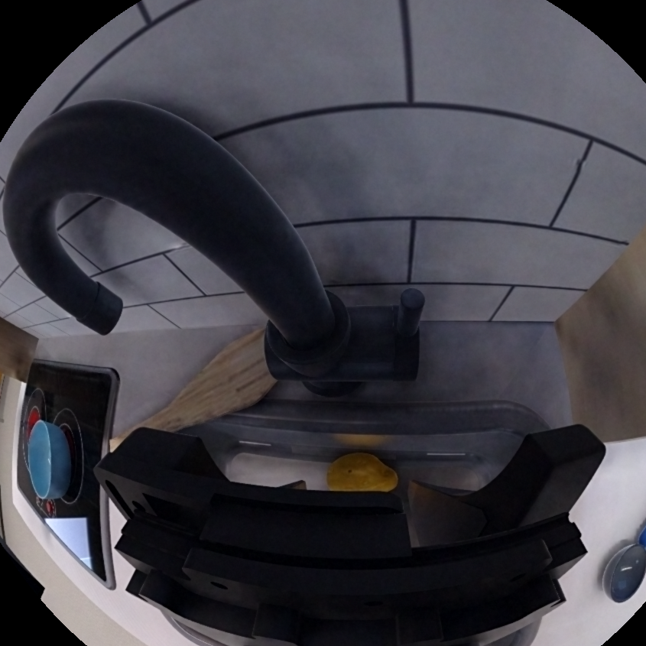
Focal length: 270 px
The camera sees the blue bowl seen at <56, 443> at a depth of 13.5 cm.
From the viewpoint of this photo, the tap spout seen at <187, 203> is 4.1 cm away.
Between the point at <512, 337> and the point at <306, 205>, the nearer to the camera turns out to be the point at <306, 205>.
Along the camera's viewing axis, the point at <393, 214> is 7.7 cm out.
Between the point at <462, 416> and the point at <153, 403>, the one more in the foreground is the point at <462, 416>.
